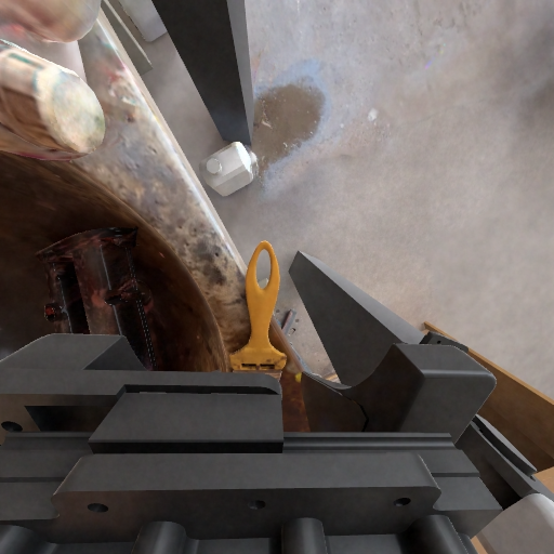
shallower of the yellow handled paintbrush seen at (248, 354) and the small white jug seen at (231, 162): yellow handled paintbrush
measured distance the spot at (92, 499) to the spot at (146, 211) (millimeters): 230
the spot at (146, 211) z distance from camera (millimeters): 197
